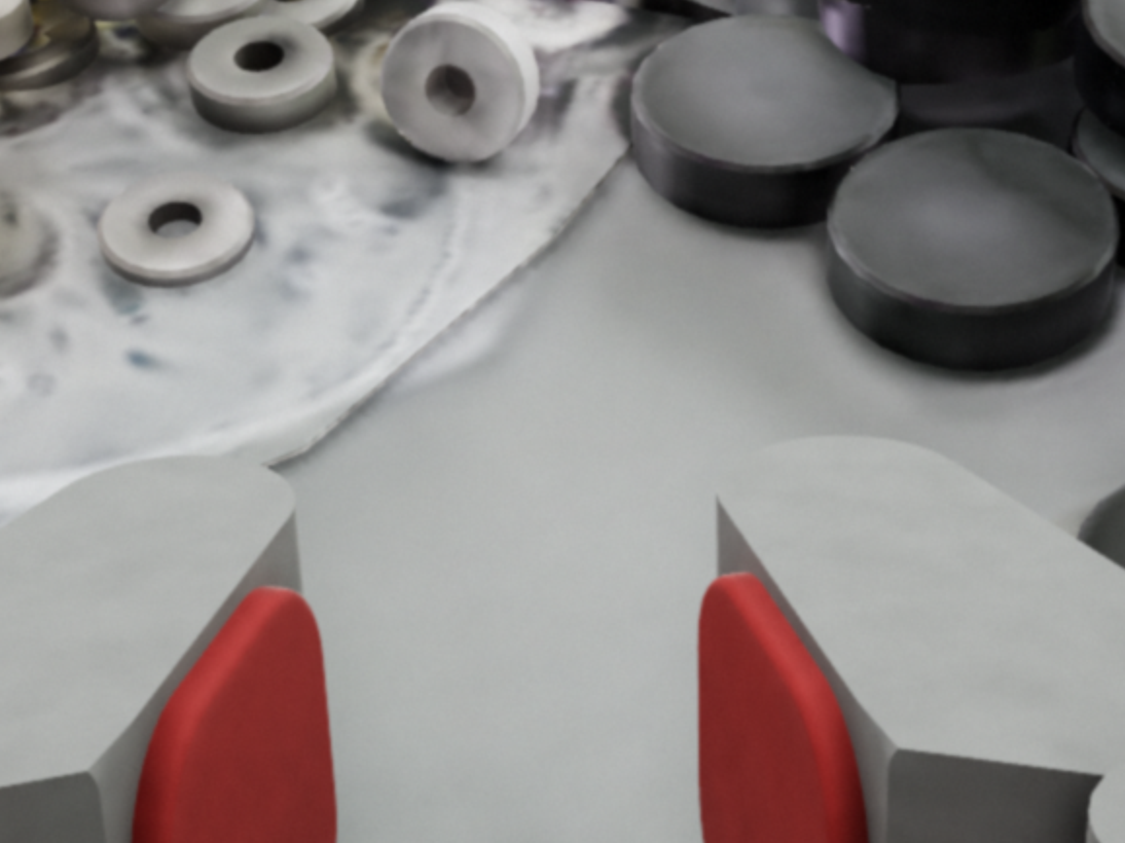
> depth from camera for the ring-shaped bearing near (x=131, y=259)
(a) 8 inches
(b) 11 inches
(b)
